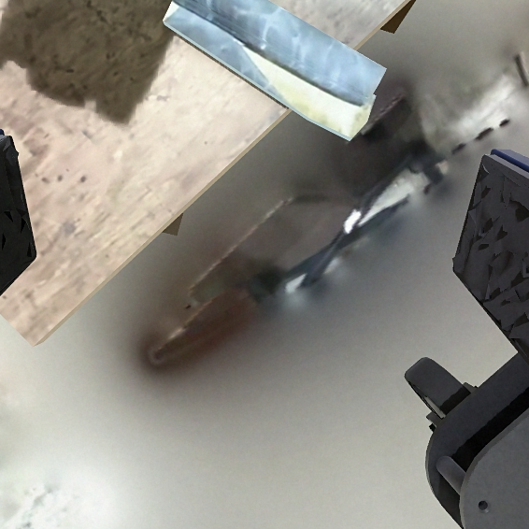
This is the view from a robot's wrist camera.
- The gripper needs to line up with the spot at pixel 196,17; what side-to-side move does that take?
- Estimate: 35 millimetres left.
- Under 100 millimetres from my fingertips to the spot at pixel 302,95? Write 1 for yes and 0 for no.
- 0
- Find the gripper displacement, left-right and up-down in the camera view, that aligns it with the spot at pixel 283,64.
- Translate 19 millimetres right and 11 millimetres up.
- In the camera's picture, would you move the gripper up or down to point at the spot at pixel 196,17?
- Up, in the image.
